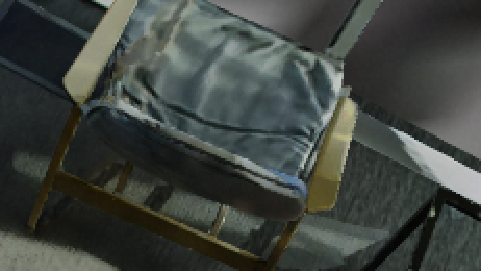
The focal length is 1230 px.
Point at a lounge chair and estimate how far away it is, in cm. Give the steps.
Location: (234, 90)
Edge pixels: (62, 87), (332, 204)
Span in the image = sqrt((332 - 62)^2 + (204 - 87)^2) = 294 px
Real span: about 75.1 cm
Distance from the camera = focal length * real span / span in the image = 1230 * 75.1 / 294 = 314.2 cm
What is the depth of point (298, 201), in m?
2.785
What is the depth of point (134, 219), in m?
3.501
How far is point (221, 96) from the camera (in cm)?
343.4
